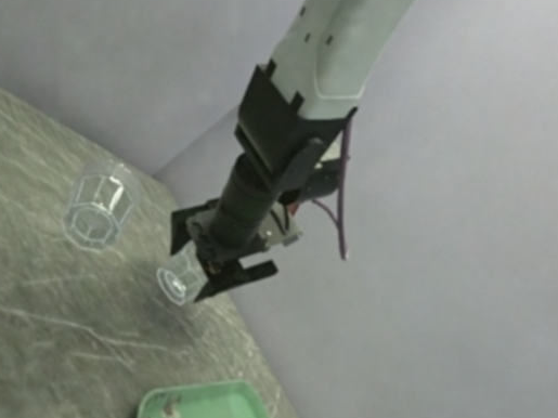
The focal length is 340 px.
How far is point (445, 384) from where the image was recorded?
25.45 inches

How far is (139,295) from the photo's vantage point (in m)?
0.40

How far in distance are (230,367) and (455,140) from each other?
1.917 feet

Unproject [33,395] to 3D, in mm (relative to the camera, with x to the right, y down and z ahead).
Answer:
(-171, 130, 183)

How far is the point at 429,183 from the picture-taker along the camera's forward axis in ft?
2.44

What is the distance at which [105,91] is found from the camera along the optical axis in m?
0.59

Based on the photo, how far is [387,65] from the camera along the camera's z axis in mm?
818

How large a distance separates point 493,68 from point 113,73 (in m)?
0.67

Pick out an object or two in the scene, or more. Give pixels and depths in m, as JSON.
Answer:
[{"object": "clear glass", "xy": [105, 201], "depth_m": 0.340}]

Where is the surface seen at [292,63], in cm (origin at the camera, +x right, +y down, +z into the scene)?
(0.1, -9.7, 27.8)

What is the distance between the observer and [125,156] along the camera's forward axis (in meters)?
0.74

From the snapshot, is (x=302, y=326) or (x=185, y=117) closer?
(x=302, y=326)

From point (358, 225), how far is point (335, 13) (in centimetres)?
53.2

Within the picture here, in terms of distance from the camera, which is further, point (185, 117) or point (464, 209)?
point (185, 117)

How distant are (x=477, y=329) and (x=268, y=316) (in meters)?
0.37

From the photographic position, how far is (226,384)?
0.42 m

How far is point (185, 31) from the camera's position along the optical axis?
2.023ft
